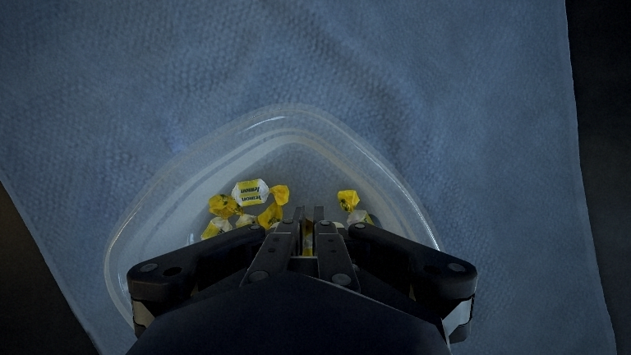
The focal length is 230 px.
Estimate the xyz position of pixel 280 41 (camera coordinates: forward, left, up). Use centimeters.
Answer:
(15.7, 2.3, 9.1)

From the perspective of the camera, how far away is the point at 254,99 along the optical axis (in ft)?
0.532

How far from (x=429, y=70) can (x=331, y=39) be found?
0.068 m

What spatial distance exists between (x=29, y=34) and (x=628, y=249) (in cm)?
46.9

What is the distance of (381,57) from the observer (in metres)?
0.151

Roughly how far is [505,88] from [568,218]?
4.48 inches

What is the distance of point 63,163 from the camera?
172 mm

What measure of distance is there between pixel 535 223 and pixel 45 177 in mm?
372

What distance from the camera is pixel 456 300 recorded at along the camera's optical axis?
81mm

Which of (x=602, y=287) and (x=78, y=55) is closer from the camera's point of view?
(x=78, y=55)

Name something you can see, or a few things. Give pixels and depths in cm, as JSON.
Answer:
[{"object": "sweet", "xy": [243, 191], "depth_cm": 15.9}, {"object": "wrapped candy", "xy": [349, 196], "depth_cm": 16.5}]

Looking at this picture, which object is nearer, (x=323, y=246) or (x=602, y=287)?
(x=323, y=246)

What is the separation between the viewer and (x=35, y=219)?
7.04 inches

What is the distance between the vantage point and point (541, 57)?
158 millimetres

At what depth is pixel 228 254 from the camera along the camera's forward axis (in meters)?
0.116

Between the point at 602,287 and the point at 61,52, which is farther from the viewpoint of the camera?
the point at 602,287

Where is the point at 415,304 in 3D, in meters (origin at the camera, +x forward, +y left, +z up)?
(0.071, -0.030, -0.038)

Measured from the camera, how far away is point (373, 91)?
0.520ft
